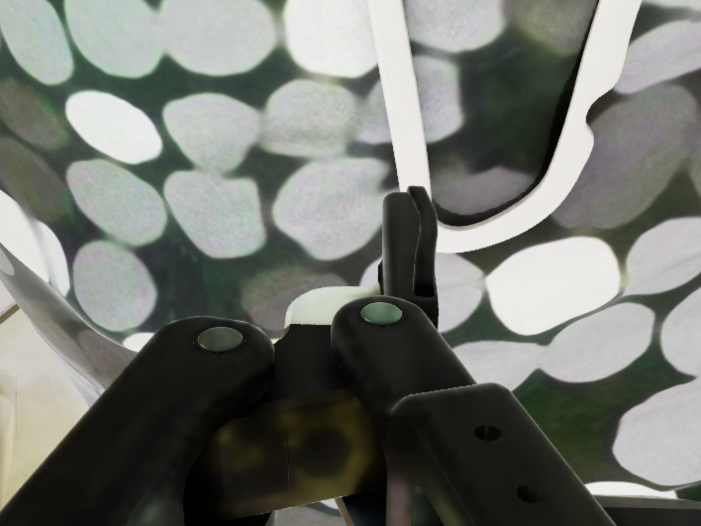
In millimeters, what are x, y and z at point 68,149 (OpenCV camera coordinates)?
(-117, -47, 449)

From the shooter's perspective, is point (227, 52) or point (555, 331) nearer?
point (227, 52)

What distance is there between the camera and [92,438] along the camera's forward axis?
103 mm

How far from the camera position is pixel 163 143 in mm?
423

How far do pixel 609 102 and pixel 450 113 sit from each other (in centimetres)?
6.0

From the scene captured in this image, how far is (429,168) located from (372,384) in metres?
0.303

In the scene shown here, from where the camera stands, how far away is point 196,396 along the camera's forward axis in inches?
4.33

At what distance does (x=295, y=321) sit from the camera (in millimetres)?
134

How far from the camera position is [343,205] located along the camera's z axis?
423 mm

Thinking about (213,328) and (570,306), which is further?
(570,306)

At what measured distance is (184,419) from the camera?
0.107 m

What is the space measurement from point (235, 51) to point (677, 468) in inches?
12.45

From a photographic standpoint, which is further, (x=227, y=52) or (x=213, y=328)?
(x=227, y=52)

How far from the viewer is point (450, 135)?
0.398 meters

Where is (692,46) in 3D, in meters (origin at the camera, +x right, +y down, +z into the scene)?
(0.119, -0.075, 0.376)

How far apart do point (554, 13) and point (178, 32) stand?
126 millimetres

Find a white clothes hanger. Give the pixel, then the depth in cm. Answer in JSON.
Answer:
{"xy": [519, 218], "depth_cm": 40.7}

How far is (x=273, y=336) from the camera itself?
19.03 inches
